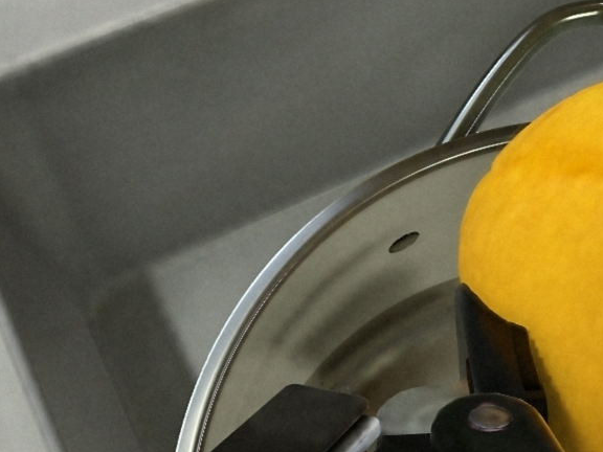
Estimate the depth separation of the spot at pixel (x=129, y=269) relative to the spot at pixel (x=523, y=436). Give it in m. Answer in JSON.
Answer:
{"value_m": 0.133}
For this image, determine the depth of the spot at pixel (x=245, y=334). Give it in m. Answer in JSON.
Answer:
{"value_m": 0.184}
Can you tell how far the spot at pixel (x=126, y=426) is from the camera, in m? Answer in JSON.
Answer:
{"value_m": 0.234}
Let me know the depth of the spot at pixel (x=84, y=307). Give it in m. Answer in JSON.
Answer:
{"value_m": 0.251}
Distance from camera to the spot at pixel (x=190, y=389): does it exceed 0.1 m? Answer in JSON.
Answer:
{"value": true}
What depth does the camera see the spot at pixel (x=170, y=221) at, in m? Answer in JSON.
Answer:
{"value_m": 0.248}
